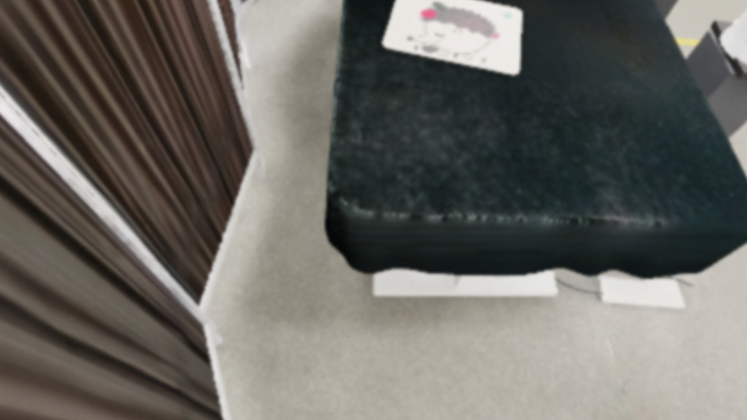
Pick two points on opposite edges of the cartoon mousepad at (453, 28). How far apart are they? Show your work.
True size ≈ 25.6 cm
Opposite edges: (392, 15), (520, 43)
Apparent size = √((520 − 392)² + (43 − 15)²) = 131 px
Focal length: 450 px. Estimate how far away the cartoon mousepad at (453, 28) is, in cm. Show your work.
Distance from the camera = focal length × true size ÷ apparent size = 450 × 25.6 ÷ 131 = 87.9 cm
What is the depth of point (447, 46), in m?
0.846
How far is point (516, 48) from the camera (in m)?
0.873
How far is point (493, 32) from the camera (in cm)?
89.1
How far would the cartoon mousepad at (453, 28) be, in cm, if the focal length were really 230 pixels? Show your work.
Distance from the camera = focal length × true size ÷ apparent size = 230 × 25.6 ÷ 131 = 44.9 cm
